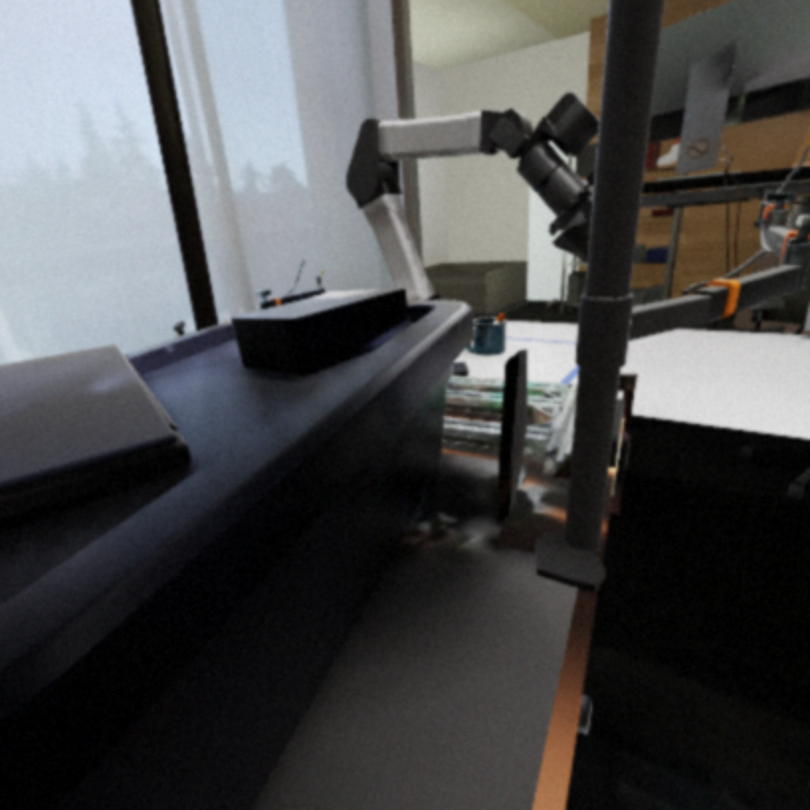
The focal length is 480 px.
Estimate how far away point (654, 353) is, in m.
1.310
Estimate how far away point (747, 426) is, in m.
0.869
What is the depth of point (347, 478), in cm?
27.8
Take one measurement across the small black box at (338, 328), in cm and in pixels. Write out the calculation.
True size ≈ 18.2 cm
Edges: (239, 354), (407, 311)
Apparent size = √((407 - 239)² + (354 - 311)²) = 173 px
